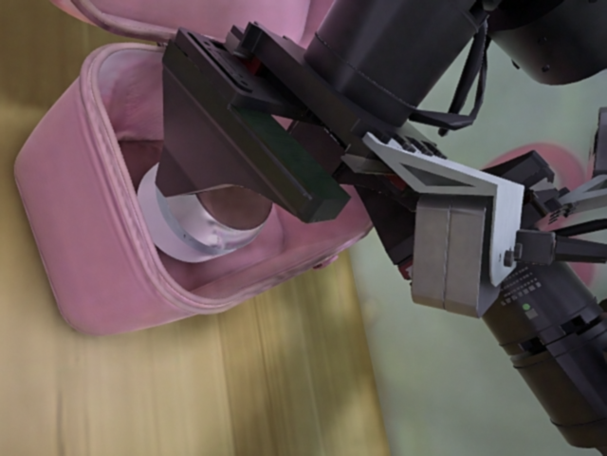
Q1. Please tell me the depth of point (104, 349) as seen from the camera. Measure in metres.
A1. 0.208

Q2. I'm checking: point (156, 154) further than 0.2 m from the camera? Return a boolean.
A2. True

Q3. From the camera's point of view, is point (229, 356) or point (217, 218) farther away?
A3. point (229, 356)

Q4. Is it the case that point (81, 115) is closer to the camera than point (587, 205)? Return a boolean.
A4. True

Q5. What is the direct line distance between point (229, 356) and point (502, 40)? Measure in metres.
A5. 0.248

Q6. How far is point (502, 40) from me, looking through this camera? Measure in metres.
A6. 0.176

